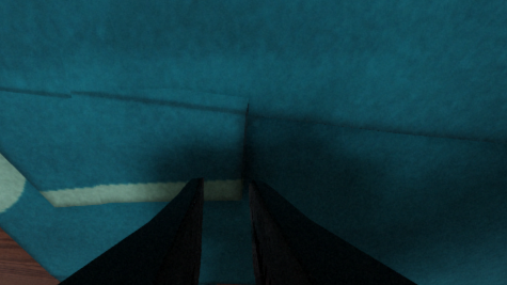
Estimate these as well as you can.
How far is the surface at column 470, row 203 laterally from where the fingertips are in centimeters? Tell me briefly. Something like 13.9 cm right.
How far should the end effector advance along its axis to be level with the surface at column 470, row 203 in centimeters? Tell me briefly. Still 3.2 cm.
